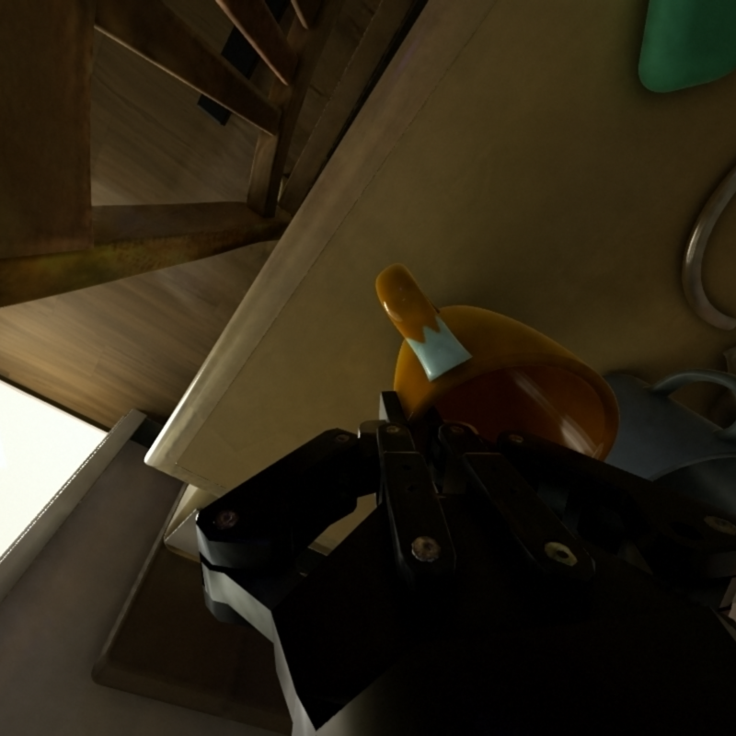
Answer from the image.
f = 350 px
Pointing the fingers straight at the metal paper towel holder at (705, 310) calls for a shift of eight inches to the right and one inch up.
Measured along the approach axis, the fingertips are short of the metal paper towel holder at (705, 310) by three inches.
